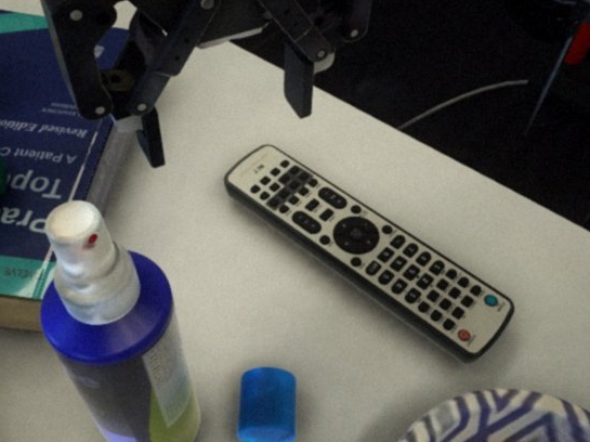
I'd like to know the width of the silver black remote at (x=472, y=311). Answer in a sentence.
The real width of the silver black remote at (x=472, y=311) is roughly 0.050 m.

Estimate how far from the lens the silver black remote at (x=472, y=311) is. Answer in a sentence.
In this image, the depth of the silver black remote at (x=472, y=311) is roughly 0.381 m.

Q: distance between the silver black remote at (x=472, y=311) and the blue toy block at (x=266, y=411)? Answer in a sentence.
The estimated distance from the blue toy block at (x=266, y=411) to the silver black remote at (x=472, y=311) is 0.137 m.

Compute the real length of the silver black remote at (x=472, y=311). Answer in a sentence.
In the real world, the longest dimension of the silver black remote at (x=472, y=311) is about 0.205 m.

